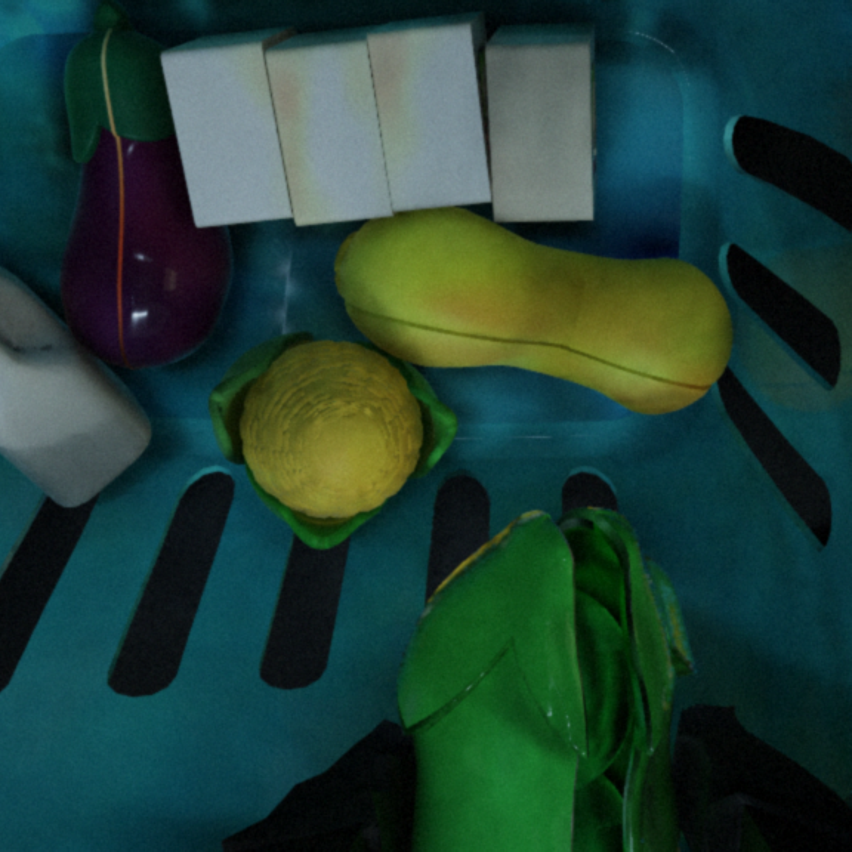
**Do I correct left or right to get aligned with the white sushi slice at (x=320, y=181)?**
left

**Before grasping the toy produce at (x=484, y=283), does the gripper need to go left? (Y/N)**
Y

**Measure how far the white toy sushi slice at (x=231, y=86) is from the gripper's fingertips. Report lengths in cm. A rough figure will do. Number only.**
16

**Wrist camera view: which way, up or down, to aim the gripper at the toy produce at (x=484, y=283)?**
up

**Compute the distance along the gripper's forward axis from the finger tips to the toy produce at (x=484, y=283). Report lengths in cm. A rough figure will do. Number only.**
12

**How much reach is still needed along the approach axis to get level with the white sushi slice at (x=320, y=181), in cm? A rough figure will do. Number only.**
13

